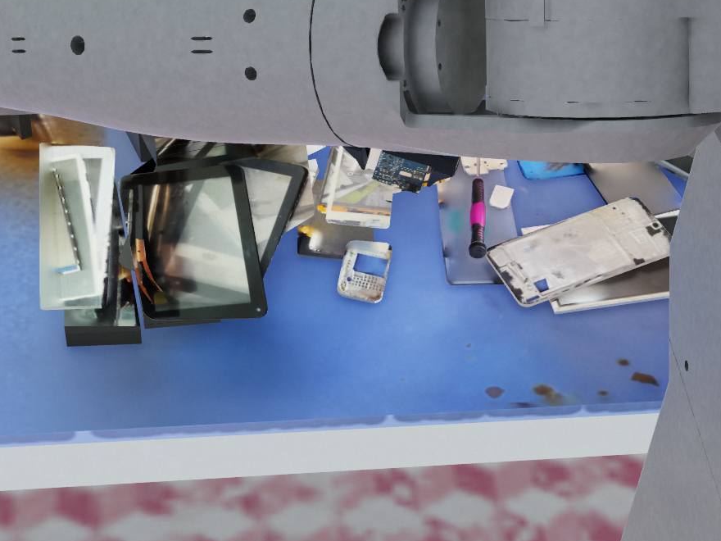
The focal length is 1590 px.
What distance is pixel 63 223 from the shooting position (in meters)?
1.48

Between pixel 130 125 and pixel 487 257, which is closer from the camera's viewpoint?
pixel 130 125

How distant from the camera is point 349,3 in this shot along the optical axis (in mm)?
807

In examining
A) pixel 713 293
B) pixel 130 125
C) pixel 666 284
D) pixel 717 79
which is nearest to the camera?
pixel 717 79

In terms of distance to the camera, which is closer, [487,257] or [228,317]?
[228,317]

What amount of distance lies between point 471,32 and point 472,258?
68.7 centimetres

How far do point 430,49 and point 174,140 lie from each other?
733 millimetres

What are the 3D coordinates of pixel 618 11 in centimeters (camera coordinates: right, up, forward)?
(12.1, 12.1, 74.6)

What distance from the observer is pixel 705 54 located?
29.82 inches

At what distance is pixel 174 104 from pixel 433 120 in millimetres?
156

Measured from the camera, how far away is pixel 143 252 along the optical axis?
1447mm

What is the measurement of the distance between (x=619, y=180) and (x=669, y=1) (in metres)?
0.85

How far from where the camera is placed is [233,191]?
152.2cm

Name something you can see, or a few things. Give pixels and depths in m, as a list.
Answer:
- tablet touch screen (195, 240): 1.475 m
- white phone housing (363, 268): 1.499 m

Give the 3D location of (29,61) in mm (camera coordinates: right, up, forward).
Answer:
(-191, 121, 916)

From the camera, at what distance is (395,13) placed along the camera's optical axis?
2.637 feet

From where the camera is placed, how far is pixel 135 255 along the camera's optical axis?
1.46 meters

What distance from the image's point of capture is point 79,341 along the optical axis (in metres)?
1.42
